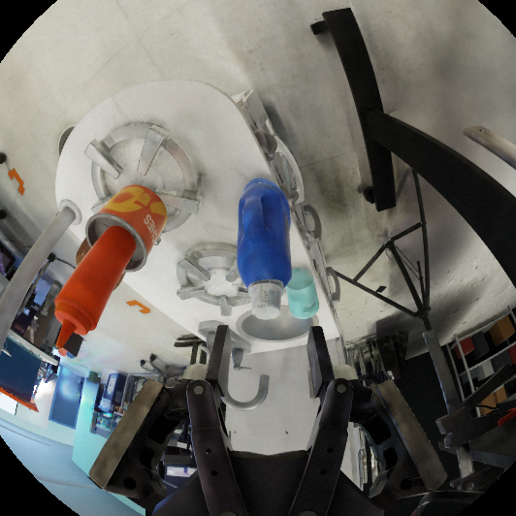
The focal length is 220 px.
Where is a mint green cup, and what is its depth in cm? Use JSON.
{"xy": [298, 287], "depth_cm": 28.1}
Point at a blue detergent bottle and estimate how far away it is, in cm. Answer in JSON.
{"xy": [267, 219], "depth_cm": 17.7}
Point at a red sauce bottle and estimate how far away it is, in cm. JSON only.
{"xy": [105, 268], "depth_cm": 13.0}
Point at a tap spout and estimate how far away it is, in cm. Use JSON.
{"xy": [230, 403], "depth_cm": 35.2}
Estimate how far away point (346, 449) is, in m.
0.30
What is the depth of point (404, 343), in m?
1.54
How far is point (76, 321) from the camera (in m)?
0.10
